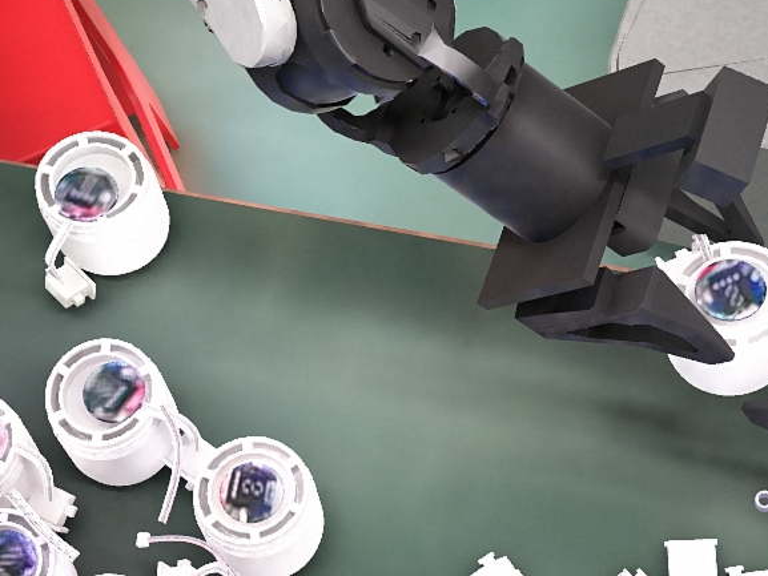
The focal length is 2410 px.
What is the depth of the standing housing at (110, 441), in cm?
108.2
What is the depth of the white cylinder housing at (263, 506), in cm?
107.1
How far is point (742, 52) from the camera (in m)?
1.790
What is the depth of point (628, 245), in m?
0.944
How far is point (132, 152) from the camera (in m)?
1.133
